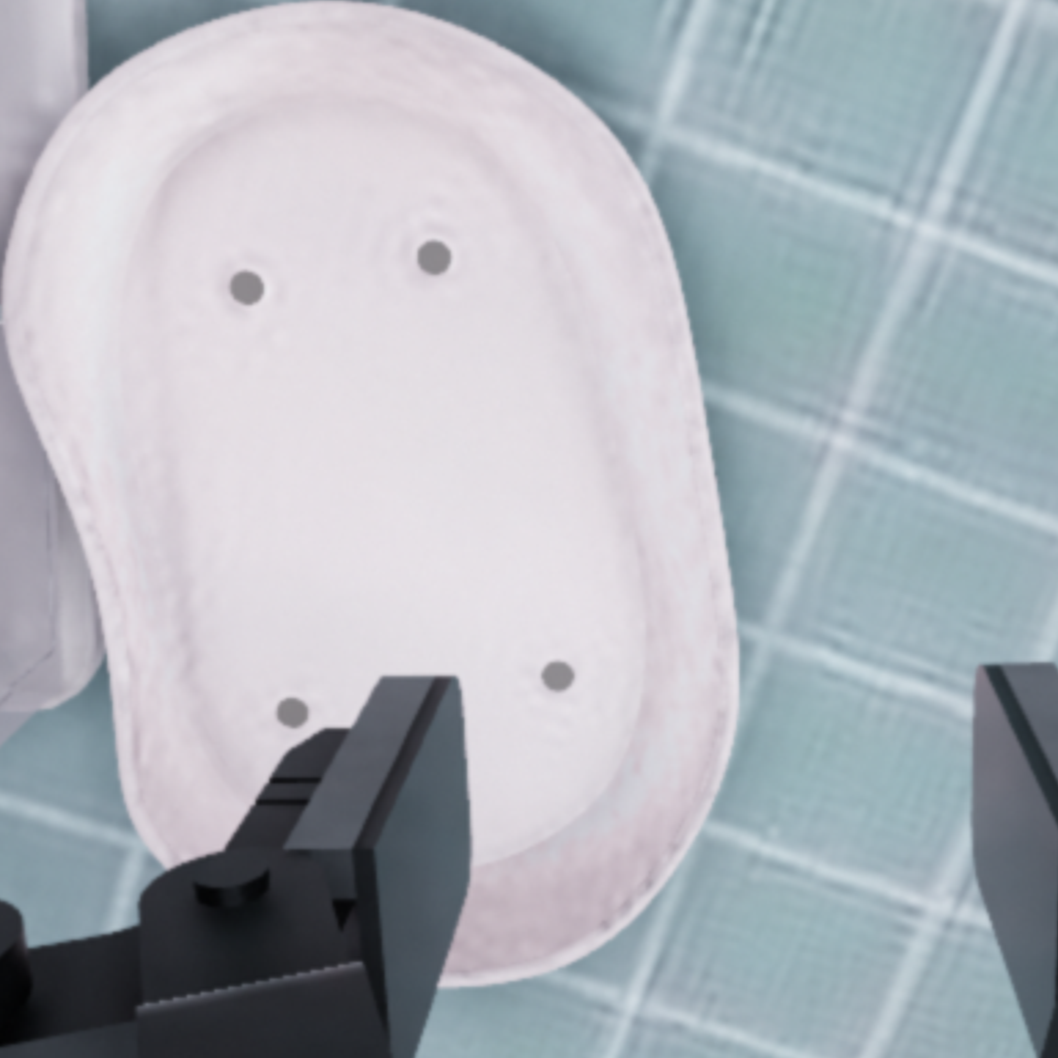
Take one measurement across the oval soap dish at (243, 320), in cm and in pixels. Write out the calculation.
Actual span ≈ 16.6 cm
Edges: (264, 8), (516, 980)
Span in the image = √((516 - 264)² + (980 - 8)²) = 1004 px
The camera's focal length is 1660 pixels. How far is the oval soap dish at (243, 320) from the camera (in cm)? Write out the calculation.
Distance = focal length · actual span / span in the image = 1660 · 16.6 / 1004 = 27.4 cm
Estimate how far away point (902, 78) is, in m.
0.271
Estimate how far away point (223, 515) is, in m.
0.286
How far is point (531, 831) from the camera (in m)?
0.302
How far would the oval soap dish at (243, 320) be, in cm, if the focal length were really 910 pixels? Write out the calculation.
Distance = focal length · actual span / span in the image = 910 · 16.6 / 1004 = 15.0 cm
